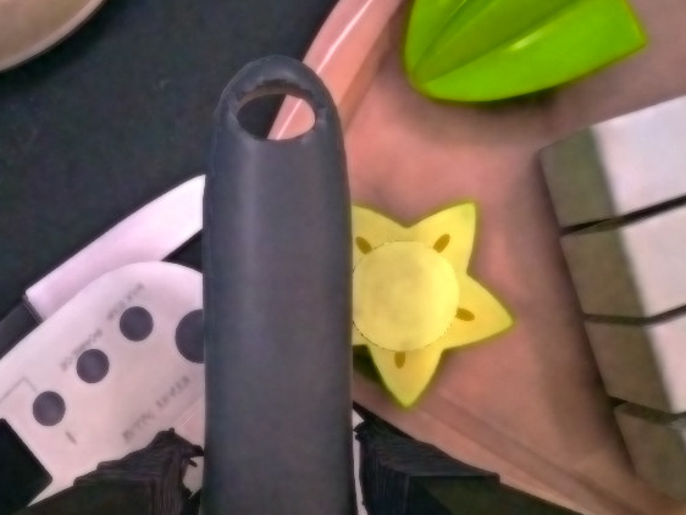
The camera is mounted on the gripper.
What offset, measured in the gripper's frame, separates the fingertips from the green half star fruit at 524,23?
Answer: 5.6 centimeters to the right, then 6.2 centimeters up, then 7.6 centimeters forward.
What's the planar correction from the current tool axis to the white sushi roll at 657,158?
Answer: 8.4 centimeters to the right, then 3.6 centimeters up.
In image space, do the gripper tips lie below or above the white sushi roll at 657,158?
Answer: Below.
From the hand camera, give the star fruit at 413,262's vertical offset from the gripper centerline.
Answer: 1.3 centimeters up.
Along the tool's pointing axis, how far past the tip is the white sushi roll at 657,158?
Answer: 5.8 centimeters.
